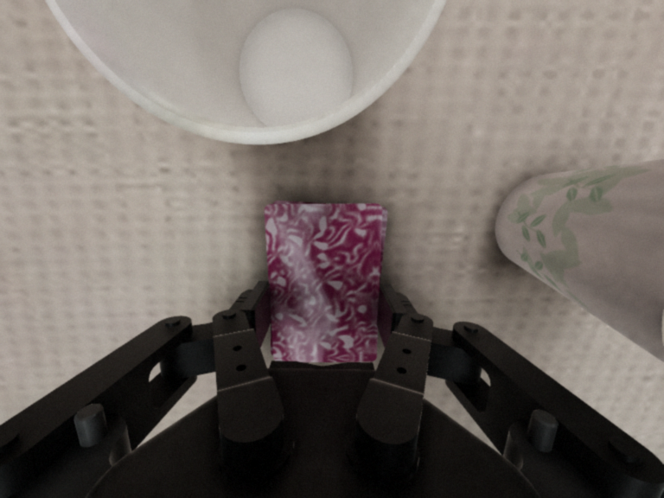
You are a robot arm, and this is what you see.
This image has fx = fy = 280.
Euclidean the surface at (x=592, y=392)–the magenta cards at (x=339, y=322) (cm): 17
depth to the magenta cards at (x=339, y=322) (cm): 15
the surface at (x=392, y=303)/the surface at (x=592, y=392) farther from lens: surface at (x=592, y=392)
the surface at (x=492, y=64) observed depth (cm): 13
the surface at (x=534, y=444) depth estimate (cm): 6
